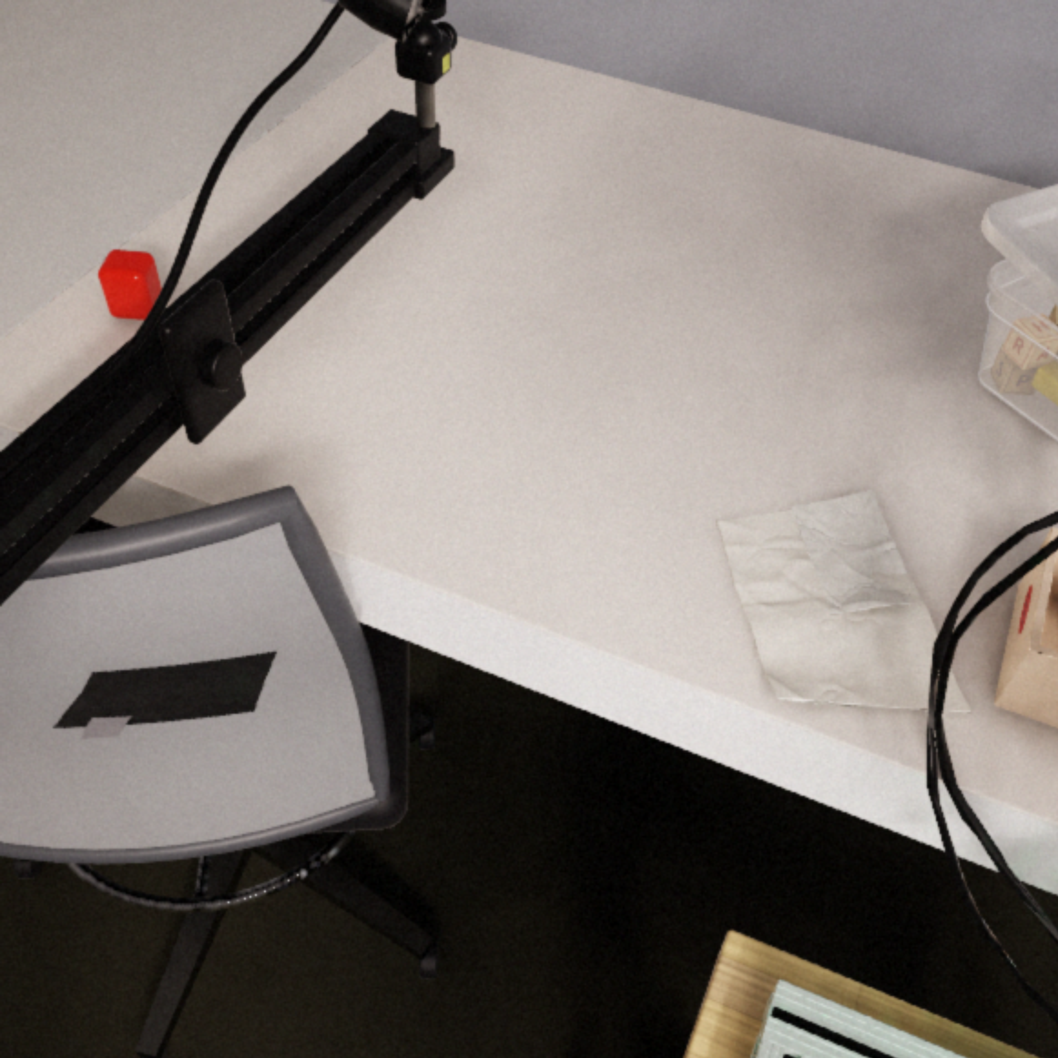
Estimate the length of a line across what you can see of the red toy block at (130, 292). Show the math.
True span ≈ 5.4 cm
Endpoints: (130, 251), (130, 318)
Span in pixels = 318 - 251 = 67 px
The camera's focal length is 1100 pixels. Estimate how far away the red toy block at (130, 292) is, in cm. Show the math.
Depth = focal length * true span / span in pixels = 1100 * 5.4 / 67 = 88.7 cm
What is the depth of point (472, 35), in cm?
130.5
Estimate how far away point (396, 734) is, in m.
1.09
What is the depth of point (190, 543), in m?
0.62
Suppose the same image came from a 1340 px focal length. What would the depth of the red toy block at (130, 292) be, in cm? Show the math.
Depth = focal length * true span / span in pixels = 1340 * 5.4 / 67 = 108.0 cm
